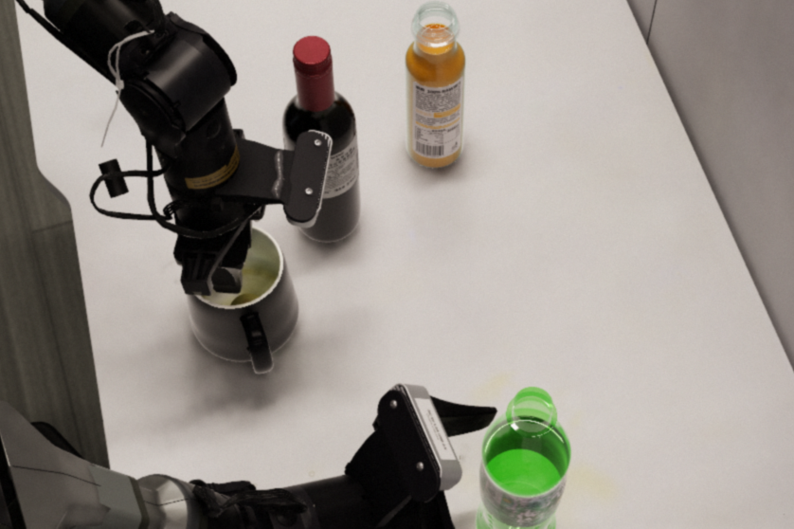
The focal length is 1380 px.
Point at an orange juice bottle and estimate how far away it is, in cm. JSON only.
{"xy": [435, 36], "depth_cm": 114.6}
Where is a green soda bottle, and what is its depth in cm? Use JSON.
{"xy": [522, 482], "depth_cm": 93.8}
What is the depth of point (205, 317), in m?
1.125
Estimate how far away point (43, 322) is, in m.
2.037
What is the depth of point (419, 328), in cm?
120.1
